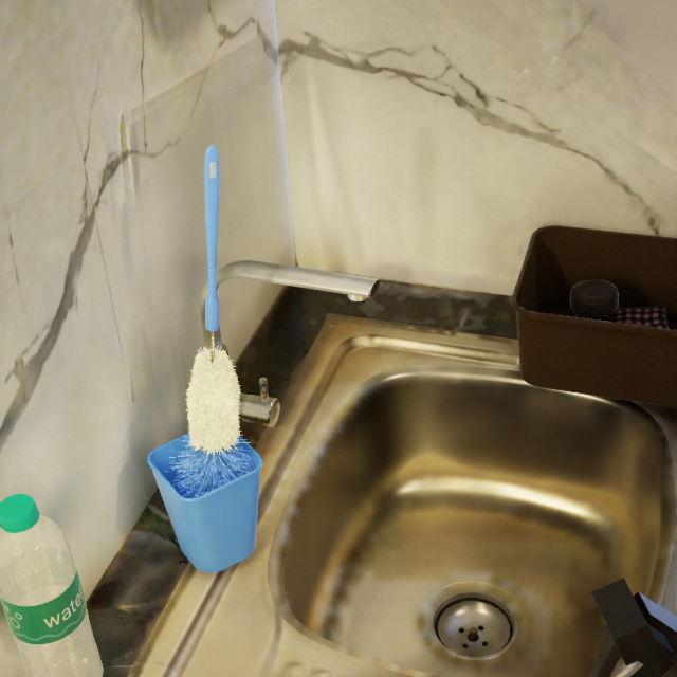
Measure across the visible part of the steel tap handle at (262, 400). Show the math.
Real size ≈ 3.5 cm
Endpoints: (246, 397), (280, 405)
Size in pixels = √((280 − 246)² + (405 − 397)²) = 35 px
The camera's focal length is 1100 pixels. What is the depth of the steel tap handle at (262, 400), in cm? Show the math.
Distance = focal length × real size ÷ size in pixels = 1100 × 3.5 ÷ 35 = 110.0 cm
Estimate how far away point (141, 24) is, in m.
0.935
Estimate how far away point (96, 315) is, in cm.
93.1
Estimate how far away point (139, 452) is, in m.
1.048
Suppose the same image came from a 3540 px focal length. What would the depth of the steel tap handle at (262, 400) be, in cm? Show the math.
Distance = focal length × real size ÷ size in pixels = 3540 × 3.5 ÷ 35 = 354.0 cm
